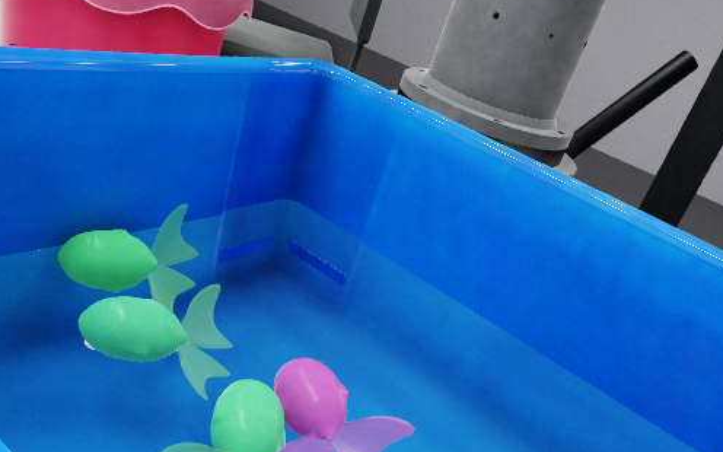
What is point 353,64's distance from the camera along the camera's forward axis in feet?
6.840

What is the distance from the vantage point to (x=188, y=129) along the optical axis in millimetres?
215

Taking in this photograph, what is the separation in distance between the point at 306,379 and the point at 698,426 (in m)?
0.117

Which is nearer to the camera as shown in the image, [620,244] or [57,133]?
[57,133]

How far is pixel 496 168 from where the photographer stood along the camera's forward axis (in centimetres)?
22.3

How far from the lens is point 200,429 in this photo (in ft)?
0.624

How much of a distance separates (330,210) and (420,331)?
0.191ft

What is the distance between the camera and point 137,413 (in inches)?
7.42

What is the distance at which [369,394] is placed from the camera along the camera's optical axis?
0.227 m

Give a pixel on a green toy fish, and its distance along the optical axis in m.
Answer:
[86, 261], 0.191 m

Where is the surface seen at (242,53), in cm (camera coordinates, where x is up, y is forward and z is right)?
(45.9, 185.5, -31.6)

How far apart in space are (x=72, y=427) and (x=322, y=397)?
6.7 cm

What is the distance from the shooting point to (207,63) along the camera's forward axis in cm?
21.4

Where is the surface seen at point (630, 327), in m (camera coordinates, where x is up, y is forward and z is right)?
(-0.030, 0.204, 0.080)

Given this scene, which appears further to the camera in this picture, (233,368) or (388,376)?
(388,376)

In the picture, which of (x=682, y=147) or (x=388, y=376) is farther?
(x=682, y=147)

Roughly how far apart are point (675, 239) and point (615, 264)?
1.8cm

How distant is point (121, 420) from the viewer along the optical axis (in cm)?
18.4
